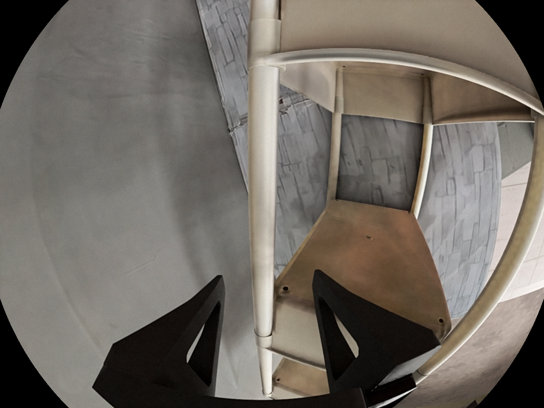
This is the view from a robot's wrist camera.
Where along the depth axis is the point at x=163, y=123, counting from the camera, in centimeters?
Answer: 27.0 cm.
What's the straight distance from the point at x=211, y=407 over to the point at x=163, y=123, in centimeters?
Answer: 34.2 cm.
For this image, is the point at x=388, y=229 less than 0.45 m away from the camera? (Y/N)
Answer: Y.
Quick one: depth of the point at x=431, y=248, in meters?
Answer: 0.284 m.
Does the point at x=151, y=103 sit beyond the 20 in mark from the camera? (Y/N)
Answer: N.
